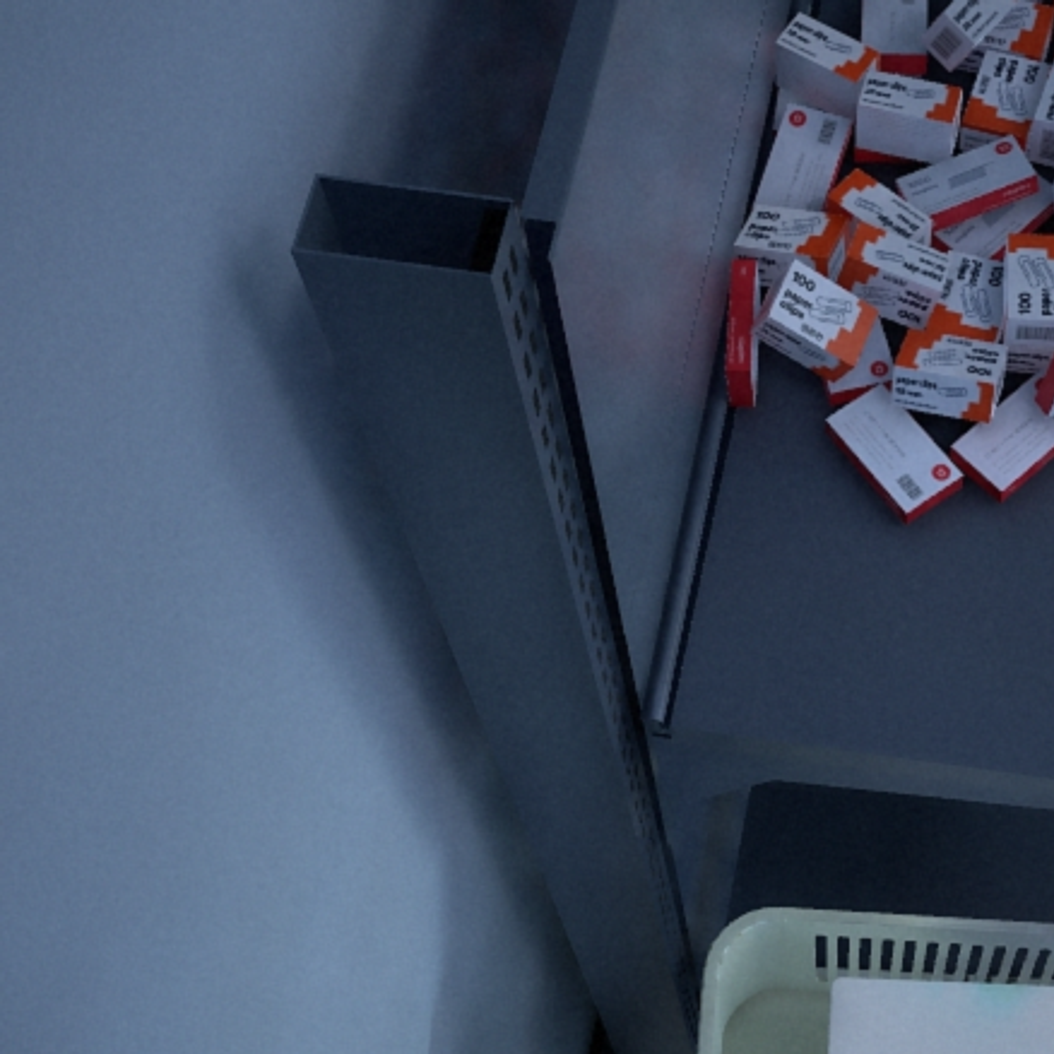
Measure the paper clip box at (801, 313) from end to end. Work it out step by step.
True span ~ 5.5 cm
Opposite edges: (768, 293), (861, 349)
Apparent span = sqrt((861 - 768)**2 + (349 - 293)**2) = 109 px
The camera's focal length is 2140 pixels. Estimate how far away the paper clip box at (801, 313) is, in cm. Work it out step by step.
Distance = focal length * true span / apparent span = 2140 * 5.5 / 109 = 108.0 cm
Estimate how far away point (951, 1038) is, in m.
1.223
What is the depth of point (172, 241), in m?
0.648
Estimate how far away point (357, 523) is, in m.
0.884
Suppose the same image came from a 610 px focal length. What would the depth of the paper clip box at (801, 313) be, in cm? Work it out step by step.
Distance = focal length * true span / apparent span = 610 * 5.5 / 109 = 30.8 cm
